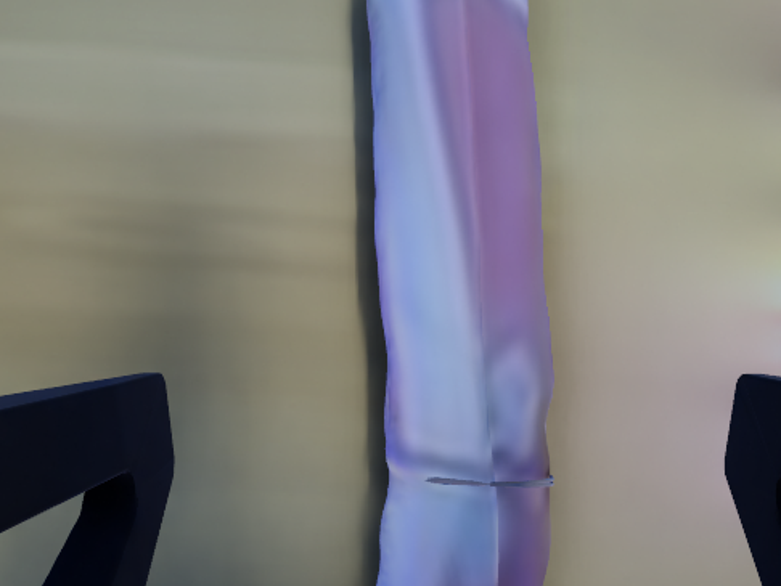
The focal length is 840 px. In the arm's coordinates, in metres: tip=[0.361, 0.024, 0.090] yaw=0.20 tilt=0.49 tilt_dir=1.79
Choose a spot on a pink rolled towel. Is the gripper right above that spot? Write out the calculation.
Pink rolled towel: at (436, 116)
Going straight down, the gripper lands at: (438, 416)
Gap right in the image ≈ 0.000 m
Gap up in the image ≈ 0.063 m
Image right, in the arm's axes = (cos(yaw), sin(yaw)) = (cos(0.20), sin(0.20)) = (0.980, 0.199)
Image up, in the arm's axes = (-sin(yaw), cos(yaw)) = (-0.199, 0.980)
Move = gap right · image right + gap up · image up = 0.000 · (0.980, 0.199) + 0.063 · (-0.199, 0.980) = (-0.013, 0.062) m
Goal = tip + move = (0.361, 0.024) + (-0.013, 0.062) = (0.348, 0.086) m
Length of the move = √((-0.013)² + 0.062²) = 0.063 m
Lined up (within 0.02 m)? 0.063 ≥ 0.02, so no
